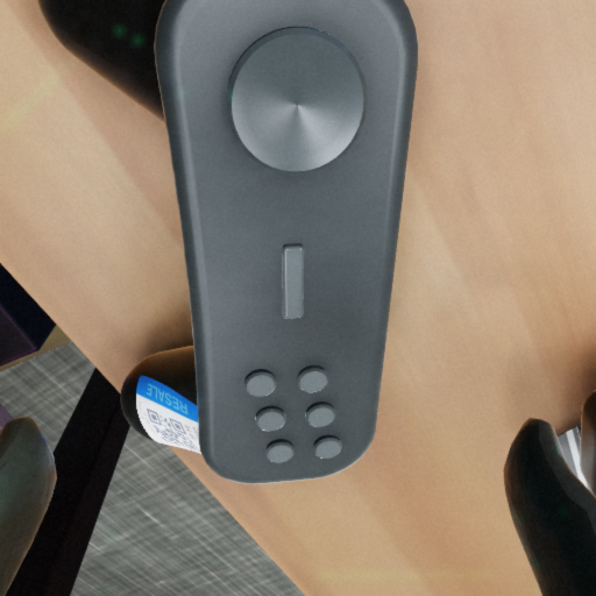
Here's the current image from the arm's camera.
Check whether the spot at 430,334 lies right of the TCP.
yes
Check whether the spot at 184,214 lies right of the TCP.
no
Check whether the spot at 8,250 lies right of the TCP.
no
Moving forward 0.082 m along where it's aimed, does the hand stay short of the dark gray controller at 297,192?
no
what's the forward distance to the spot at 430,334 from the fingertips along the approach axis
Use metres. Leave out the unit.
0.080
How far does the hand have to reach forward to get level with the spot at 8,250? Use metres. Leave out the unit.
0.085
